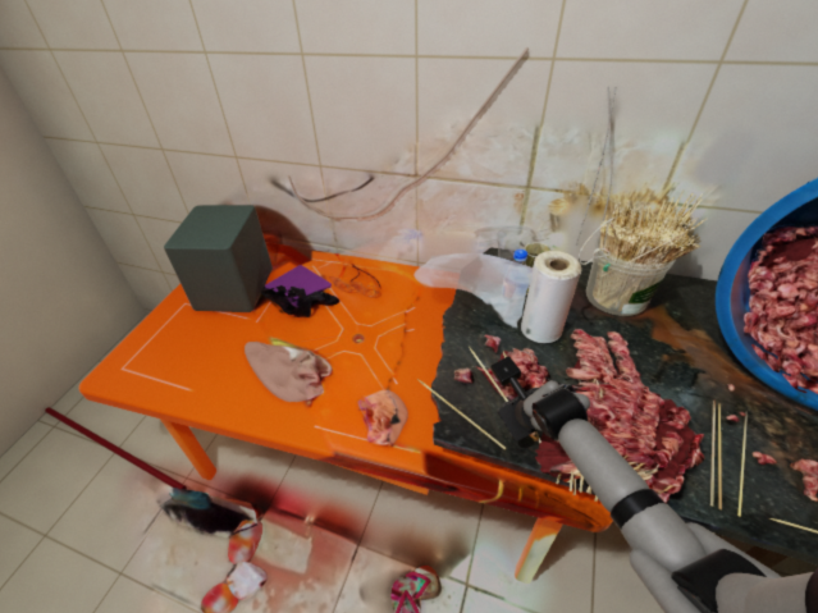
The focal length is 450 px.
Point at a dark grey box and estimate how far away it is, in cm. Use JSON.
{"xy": [213, 268], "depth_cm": 128.4}
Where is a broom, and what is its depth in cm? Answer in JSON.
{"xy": [196, 516], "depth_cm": 160.1}
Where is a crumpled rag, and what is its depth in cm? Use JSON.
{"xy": [292, 376], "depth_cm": 116.7}
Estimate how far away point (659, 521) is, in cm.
53.2
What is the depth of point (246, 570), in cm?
148.9
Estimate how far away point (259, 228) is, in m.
1.421
